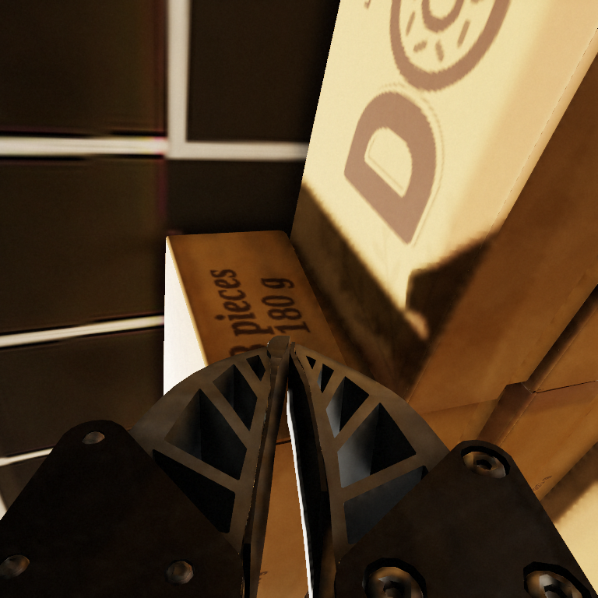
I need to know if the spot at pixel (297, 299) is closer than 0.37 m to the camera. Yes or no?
yes

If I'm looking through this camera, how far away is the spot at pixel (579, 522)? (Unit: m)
0.250

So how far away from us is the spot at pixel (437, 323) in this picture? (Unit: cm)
11.6

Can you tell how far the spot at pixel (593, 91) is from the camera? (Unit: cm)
8.1

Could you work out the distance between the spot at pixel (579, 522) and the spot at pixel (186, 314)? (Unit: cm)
23.7

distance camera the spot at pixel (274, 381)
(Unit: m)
0.088

